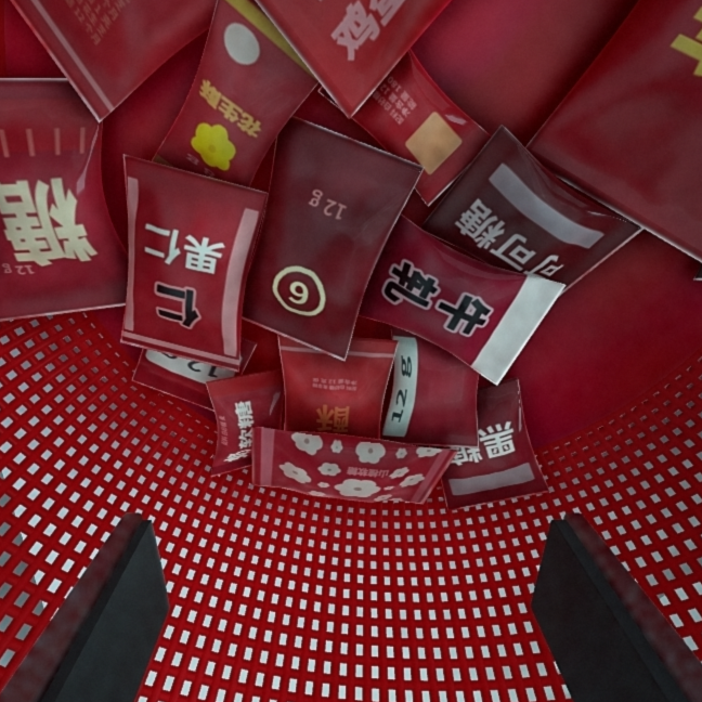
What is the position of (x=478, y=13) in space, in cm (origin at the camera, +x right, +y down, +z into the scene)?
(3.1, -8.2, 10.2)

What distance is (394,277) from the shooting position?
0.421 ft

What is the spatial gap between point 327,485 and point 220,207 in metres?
0.103

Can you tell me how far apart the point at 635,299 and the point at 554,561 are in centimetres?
9.2

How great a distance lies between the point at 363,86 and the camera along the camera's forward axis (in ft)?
0.319

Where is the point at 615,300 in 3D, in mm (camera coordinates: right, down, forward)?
(86, -17, 141)

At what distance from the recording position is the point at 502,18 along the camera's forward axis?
0.338 ft

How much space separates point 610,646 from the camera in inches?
3.01

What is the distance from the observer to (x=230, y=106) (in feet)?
0.331

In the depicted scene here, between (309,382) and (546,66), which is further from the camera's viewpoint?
(309,382)

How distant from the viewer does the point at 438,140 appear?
0.357 ft

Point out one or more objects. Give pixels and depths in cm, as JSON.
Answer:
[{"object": "maroon candy packet", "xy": [334, 189], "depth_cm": 11.4}, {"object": "red candy packet", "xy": [48, 153], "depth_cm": 10.7}, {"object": "red basket", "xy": [587, 332], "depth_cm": 14.8}, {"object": "dark candy", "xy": [489, 219], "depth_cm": 11.8}]

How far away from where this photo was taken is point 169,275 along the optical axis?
0.122m

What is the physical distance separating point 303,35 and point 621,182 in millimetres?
86

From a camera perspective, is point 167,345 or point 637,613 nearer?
point 637,613

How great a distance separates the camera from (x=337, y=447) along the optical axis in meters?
0.145

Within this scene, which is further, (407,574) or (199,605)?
(407,574)
